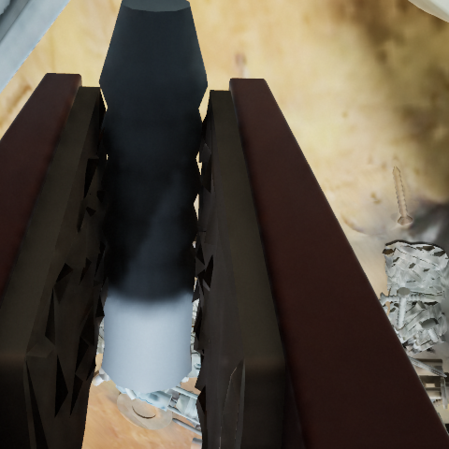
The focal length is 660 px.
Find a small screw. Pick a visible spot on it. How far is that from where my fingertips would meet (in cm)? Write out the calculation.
Where the fingertips would meet: at (153, 185), depth: about 7.0 cm
Small screw: at (404, 222), depth: about 27.5 cm
Forward = object depth - fingertip depth = 27.5 - 7.0 = 20.5 cm
Right of the fingertips: about 9.9 cm
Down from the fingertips: about 0.3 cm
Total distance = sqrt(forward^2 + right^2 + down^2) = sqrt(20.5^2 + 9.9^2 + 0.3^2) = 22.8 cm
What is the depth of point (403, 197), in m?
0.27
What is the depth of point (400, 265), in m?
0.29
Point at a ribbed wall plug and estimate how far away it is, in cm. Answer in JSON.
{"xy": [145, 297], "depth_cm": 6.6}
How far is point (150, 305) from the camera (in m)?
0.07
